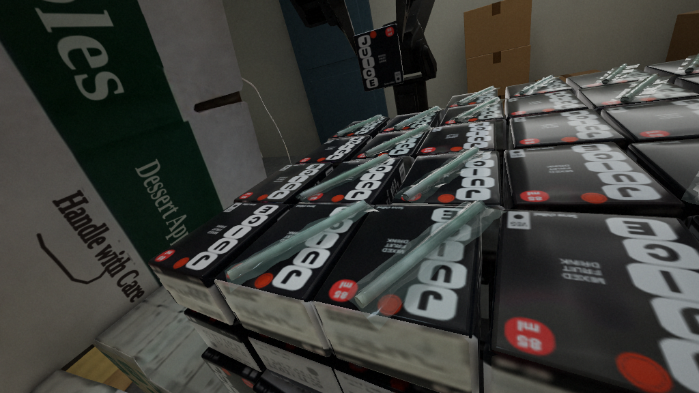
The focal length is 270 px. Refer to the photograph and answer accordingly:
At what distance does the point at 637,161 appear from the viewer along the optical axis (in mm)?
118

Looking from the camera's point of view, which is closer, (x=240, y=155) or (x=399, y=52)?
(x=399, y=52)

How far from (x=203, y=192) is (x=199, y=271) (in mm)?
304

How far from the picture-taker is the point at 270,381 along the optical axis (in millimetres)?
140

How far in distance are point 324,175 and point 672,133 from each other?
0.183 m

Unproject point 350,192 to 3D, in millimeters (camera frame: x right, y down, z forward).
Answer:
(1, -2, 150)

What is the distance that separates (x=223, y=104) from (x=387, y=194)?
1.163 feet

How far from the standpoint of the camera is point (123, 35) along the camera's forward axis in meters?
0.270

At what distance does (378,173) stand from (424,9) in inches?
17.07

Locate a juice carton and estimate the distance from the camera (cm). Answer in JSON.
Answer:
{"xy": [375, 65], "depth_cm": 30.8}

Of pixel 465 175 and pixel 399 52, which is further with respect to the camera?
pixel 399 52

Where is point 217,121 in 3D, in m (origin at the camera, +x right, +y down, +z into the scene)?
(-0.190, -0.109, 0.386)

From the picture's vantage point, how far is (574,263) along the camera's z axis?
7.4 cm

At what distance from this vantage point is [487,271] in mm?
126

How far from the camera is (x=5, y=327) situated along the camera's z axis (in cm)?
22.8

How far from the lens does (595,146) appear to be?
0.429 ft

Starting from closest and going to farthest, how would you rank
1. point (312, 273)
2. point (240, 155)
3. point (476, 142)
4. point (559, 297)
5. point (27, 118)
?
point (559, 297)
point (312, 273)
point (476, 142)
point (27, 118)
point (240, 155)

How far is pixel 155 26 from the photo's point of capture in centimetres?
29.5
